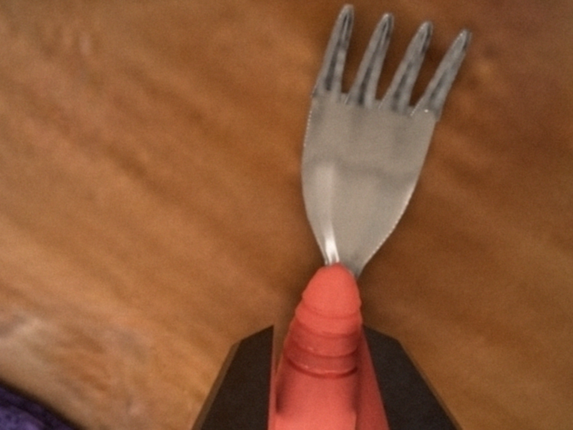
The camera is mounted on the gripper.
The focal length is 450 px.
estimated depth of the fork at pixel 367,133 (metres): 0.096
the spot at 425,242 depth estimate (metres): 0.107
spatial distance the fork at pixel 367,133 to the spot at 105,145 (metres): 0.057
the spot at 377,310 range from camera (metres): 0.114
the spot at 105,145 z-depth (metres): 0.097
the spot at 496,216 distance from lens (metres): 0.105
